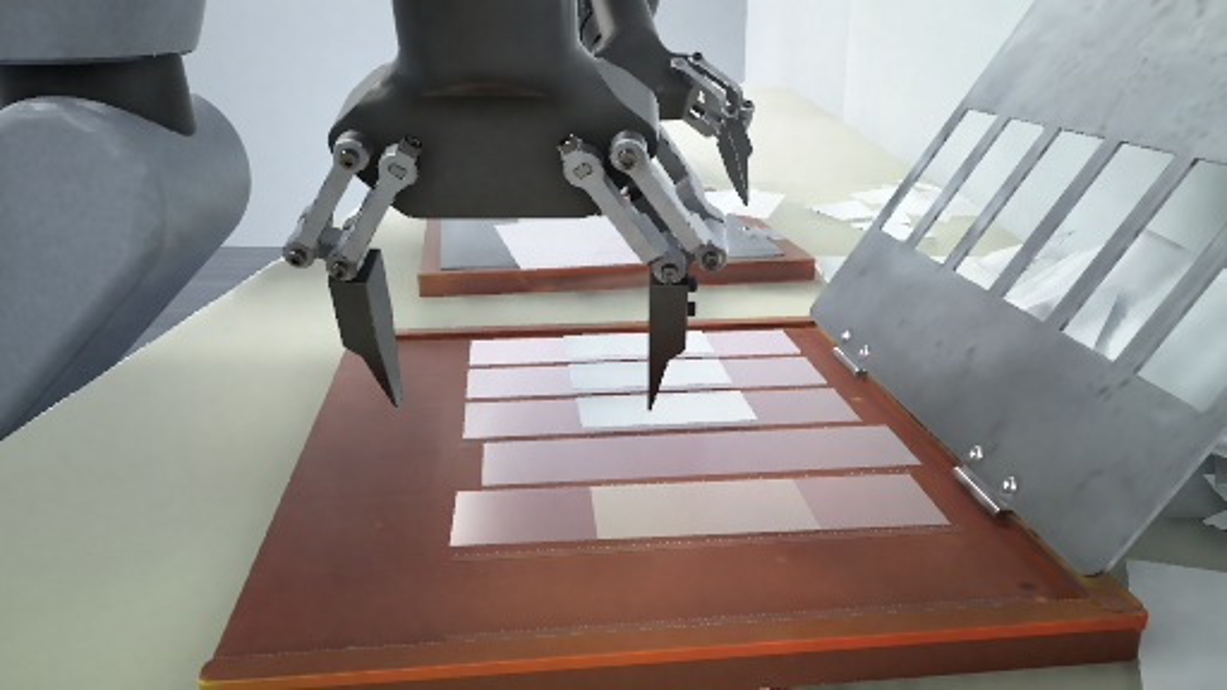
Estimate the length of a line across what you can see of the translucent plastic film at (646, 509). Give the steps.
Real size ≈ 17.2 cm
Edges: (452, 518), (927, 498)
Size in the image = √((927 - 452)² + (518 - 498)²) = 475 px
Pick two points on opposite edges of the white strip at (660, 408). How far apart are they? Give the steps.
Real size ≈ 7.6 cm
Edges: (580, 412), (749, 405)
Size in the image = √((749 - 580)² + (412 - 405)²) = 169 px
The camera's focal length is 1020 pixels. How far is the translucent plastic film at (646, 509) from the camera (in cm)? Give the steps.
Depth = focal length × real size / size in the image = 1020 × 17.2 / 475 = 36.9 cm
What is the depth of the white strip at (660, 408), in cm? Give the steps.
Depth = focal length × real size / size in the image = 1020 × 7.6 / 169 = 45.9 cm
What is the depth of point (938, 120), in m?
1.12
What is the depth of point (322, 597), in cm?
31.4
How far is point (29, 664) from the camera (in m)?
0.30
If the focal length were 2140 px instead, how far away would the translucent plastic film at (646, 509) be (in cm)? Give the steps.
Depth = focal length × real size / size in the image = 2140 × 17.2 / 475 = 77.5 cm
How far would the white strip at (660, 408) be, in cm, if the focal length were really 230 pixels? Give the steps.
Depth = focal length × real size / size in the image = 230 × 7.6 / 169 = 10.3 cm
